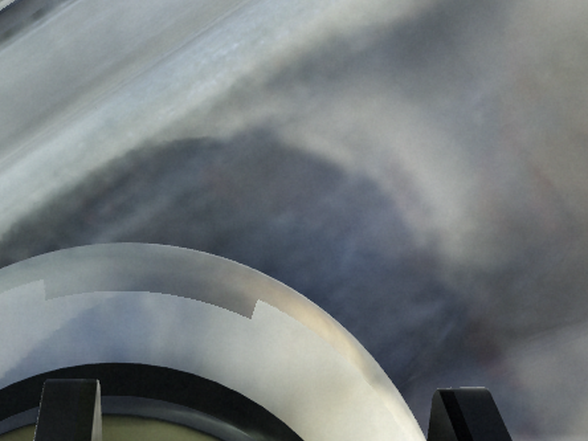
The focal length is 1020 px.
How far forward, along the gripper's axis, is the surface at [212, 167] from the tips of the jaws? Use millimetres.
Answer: Still 209mm.
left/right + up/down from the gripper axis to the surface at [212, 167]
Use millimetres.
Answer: Shift 1mm to the left and 60mm down.
